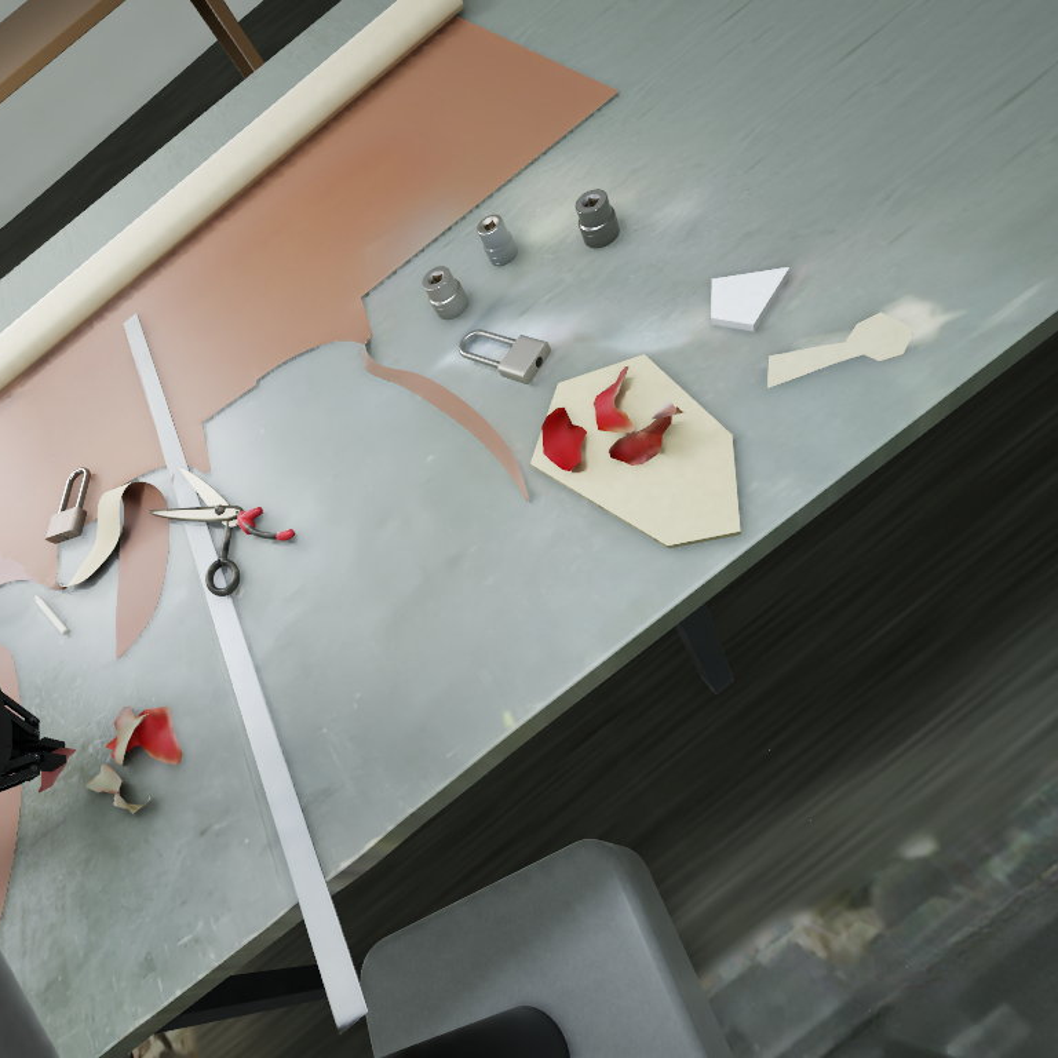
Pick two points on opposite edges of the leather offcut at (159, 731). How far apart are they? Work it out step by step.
Actual span ≈ 4.9 cm
Edge pixels: (152, 757), (167, 706)
Span in pixels = √((167 − 152)² + (757 − 706)²) = 53 px
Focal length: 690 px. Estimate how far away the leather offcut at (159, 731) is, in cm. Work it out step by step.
Distance = focal length × actual span ÷ span in pixels = 690 × 4.9 ÷ 53 = 63.8 cm
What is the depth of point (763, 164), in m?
0.71
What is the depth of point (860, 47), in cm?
73.2
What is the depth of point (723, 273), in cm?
66.4
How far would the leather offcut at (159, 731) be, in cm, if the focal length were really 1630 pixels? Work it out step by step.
Distance = focal length × actual span ÷ span in pixels = 1630 × 4.9 ÷ 53 = 150.7 cm
